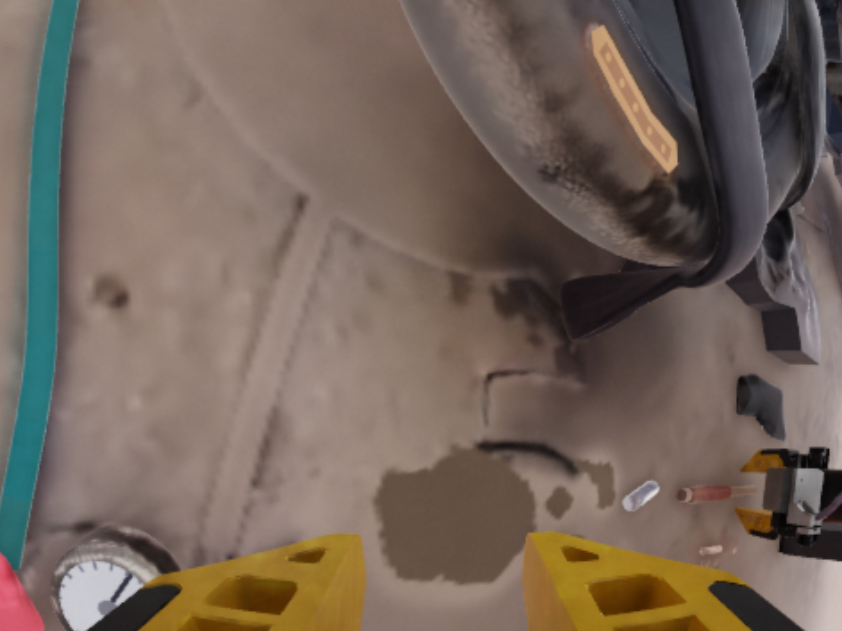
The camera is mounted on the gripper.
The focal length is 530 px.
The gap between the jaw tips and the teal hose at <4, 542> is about 21.6 centimetres.
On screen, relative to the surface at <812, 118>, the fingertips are lower.
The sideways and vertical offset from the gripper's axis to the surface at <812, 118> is 23.9 centimetres to the right and 9.4 centimetres up.
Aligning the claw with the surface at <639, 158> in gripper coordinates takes 7.4 centimetres to the right and 6.2 centimetres up.
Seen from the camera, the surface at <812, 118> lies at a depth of 26.4 centimetres.
